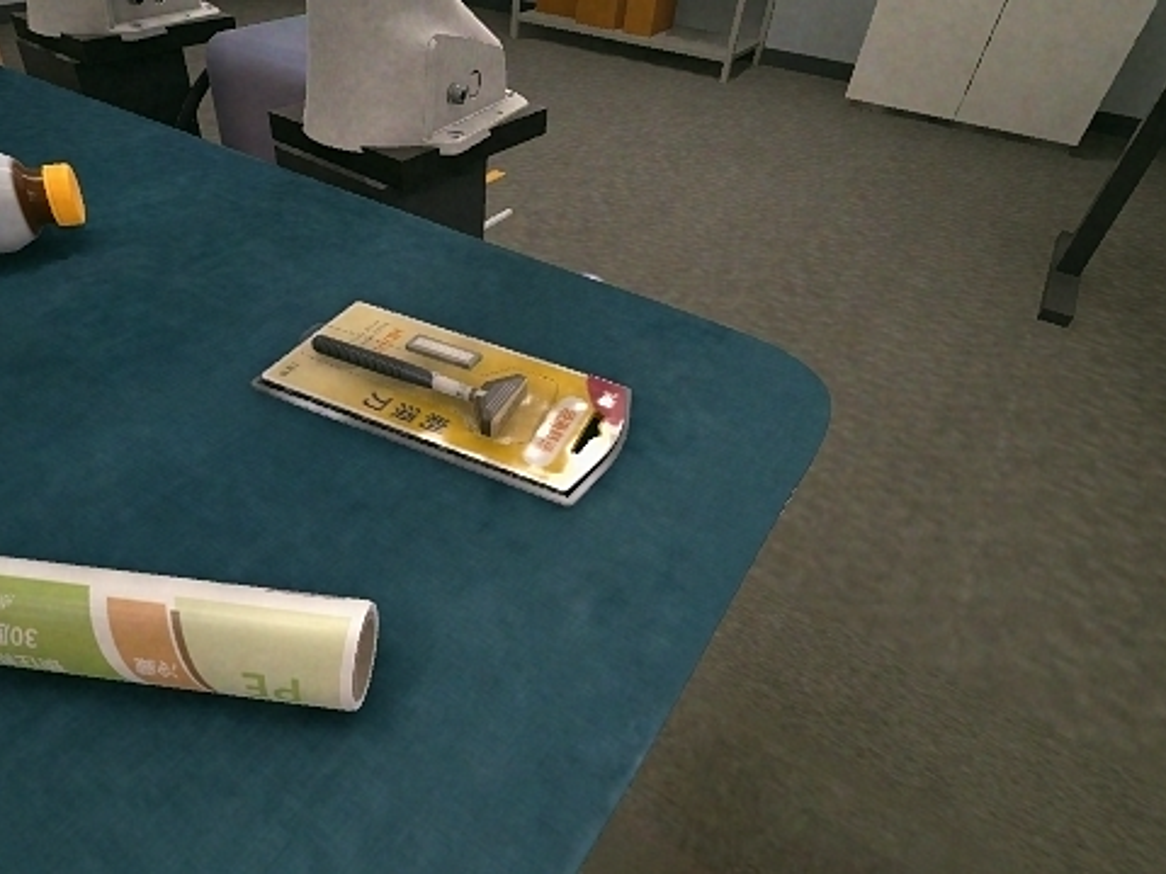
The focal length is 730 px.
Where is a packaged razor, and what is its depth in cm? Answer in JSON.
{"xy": [518, 428], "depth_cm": 35.5}
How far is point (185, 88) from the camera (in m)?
0.953
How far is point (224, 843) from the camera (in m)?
0.227
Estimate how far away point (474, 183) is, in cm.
70.5
